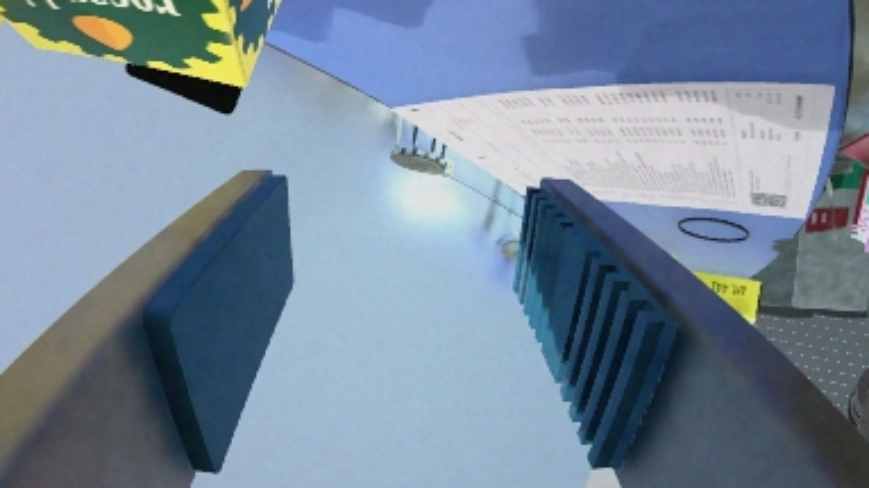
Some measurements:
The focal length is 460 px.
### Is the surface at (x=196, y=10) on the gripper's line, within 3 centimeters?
no

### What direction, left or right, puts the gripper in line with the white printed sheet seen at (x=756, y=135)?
Right for the white printed sheet seen at (x=756, y=135).

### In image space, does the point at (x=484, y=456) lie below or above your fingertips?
The point at (x=484, y=456) appears below the fingertips in the photo.

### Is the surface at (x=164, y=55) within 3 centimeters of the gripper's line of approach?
no

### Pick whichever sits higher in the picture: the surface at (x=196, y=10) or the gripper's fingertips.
The surface at (x=196, y=10) is higher in the picture.

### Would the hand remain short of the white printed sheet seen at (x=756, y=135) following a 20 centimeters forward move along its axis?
no

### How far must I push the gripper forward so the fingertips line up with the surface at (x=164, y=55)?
That'd be 5 centimeters.

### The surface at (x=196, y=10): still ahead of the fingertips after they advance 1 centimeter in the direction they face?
yes

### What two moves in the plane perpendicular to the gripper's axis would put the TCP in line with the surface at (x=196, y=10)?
It's 5 centimeters to the left and 5 centimeters up in the gripper's frame.

